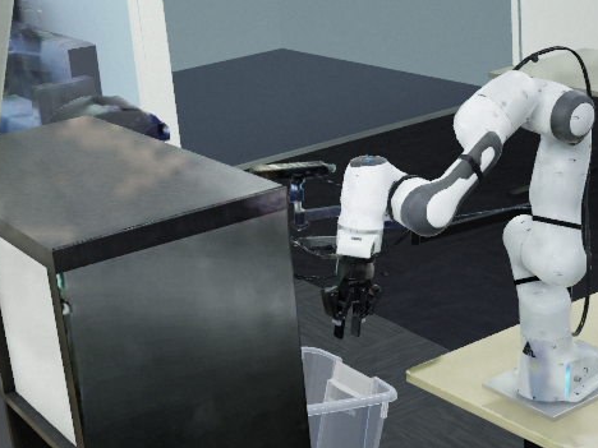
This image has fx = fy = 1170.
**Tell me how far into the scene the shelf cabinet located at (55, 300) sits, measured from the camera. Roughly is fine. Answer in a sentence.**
From the lens, the shelf cabinet located at (55, 300) is about 6 ft away.

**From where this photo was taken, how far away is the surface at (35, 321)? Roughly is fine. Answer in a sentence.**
The surface at (35, 321) sits 6 ft from the camera.

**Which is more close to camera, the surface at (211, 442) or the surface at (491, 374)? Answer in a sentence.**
Between the surface at (211, 442) and the surface at (491, 374), the one that comes first in depth is the surface at (211, 442).

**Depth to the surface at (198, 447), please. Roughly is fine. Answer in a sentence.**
The depth of the surface at (198, 447) is 6 ft.

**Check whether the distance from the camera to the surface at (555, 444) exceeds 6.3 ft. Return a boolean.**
True

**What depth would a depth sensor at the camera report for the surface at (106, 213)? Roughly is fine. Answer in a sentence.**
The surface at (106, 213) lies at roughly 6 ft from the camera.

